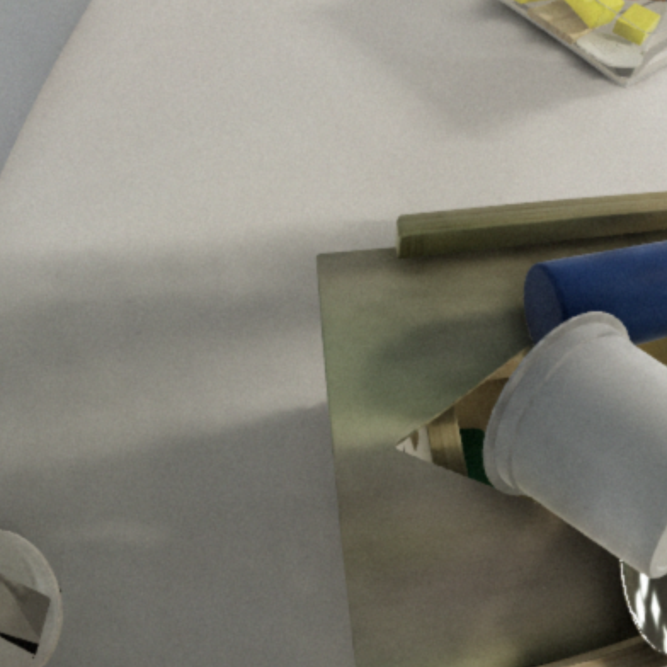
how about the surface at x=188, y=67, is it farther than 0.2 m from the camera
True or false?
true
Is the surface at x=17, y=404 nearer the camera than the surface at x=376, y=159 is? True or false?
true
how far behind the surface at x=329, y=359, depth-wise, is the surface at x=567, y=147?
0.201 m
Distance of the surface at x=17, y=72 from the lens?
0.387 m
